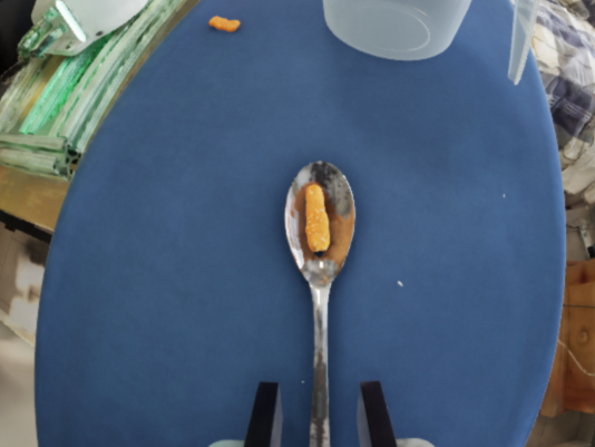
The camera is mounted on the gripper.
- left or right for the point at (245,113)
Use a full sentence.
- The point at (245,113) is positioned to the gripper's left.
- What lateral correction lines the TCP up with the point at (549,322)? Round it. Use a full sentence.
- To line the gripper up with the point at (549,322), it needs to move 13 cm right.
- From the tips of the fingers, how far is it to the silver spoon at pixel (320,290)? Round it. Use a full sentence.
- The distance from the fingertips to the silver spoon at pixel (320,290) is 5 cm.
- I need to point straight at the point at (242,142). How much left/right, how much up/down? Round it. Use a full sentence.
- The lateral and vertical move bringing the gripper in line with the point at (242,142) is 4 cm left and 9 cm up.
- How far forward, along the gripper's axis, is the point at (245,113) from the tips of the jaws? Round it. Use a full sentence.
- The gripper's remaining advance to be level with the point at (245,113) is 10 cm.
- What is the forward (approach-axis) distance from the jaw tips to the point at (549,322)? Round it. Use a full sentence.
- For the fingertips to be even with the point at (549,322), the arm must advance 4 cm.
